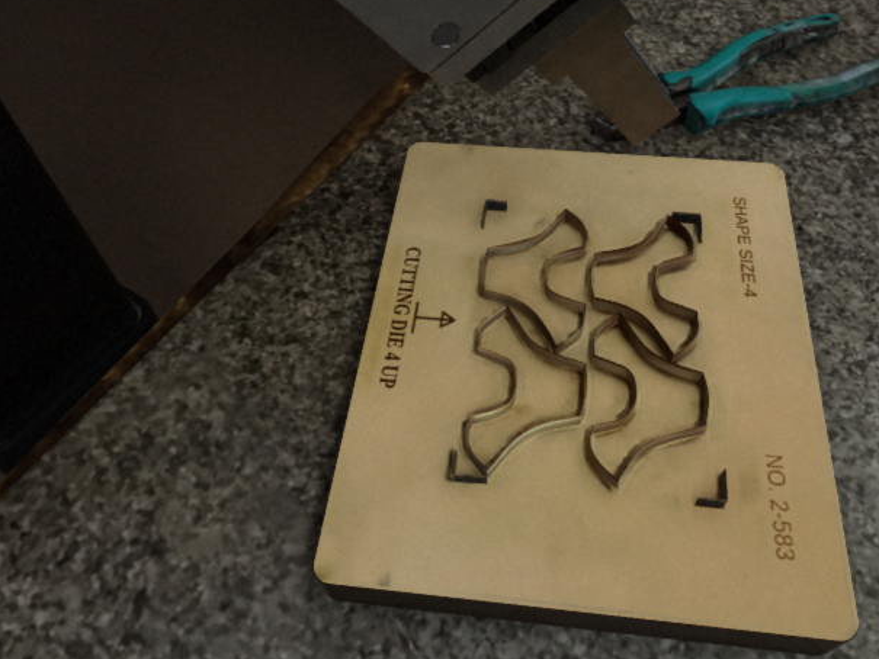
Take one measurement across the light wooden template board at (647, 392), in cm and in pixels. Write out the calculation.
True size ≈ 17.0 cm
Endpoints: (358, 359), (823, 413)
Apparent size = √((823 - 358)² + (413 - 359)²) = 468 px
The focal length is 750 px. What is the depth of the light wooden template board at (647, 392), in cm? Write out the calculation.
Depth = focal length × true size / apparent size = 750 × 17.0 / 468 = 27.2 cm
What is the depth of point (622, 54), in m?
0.19
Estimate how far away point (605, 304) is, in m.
0.29
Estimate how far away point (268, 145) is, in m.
1.78
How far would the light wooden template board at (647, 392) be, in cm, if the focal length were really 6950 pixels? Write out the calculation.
Depth = focal length × true size / apparent size = 6950 × 17.0 / 468 = 252.5 cm
